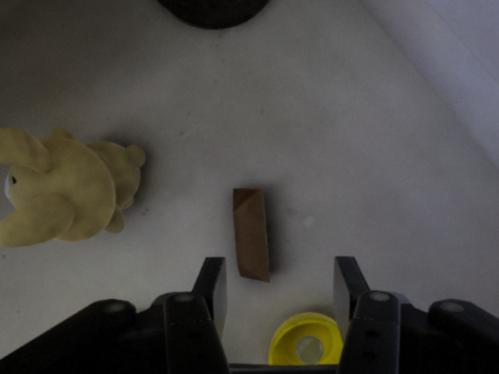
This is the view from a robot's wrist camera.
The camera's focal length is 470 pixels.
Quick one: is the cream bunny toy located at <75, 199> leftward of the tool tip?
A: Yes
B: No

A

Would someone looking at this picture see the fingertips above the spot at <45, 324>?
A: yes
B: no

A

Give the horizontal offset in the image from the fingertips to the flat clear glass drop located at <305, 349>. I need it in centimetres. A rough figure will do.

2 cm right.

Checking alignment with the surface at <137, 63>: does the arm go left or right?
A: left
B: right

A

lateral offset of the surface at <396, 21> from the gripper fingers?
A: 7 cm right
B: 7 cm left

A

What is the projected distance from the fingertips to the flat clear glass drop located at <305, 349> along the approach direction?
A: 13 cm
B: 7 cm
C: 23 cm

A

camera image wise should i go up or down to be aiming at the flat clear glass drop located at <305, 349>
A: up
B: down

B

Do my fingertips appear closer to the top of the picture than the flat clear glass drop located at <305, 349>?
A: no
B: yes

B

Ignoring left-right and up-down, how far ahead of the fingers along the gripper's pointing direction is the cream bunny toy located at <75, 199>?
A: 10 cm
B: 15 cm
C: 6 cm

C

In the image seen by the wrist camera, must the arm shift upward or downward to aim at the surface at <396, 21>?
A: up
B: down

A

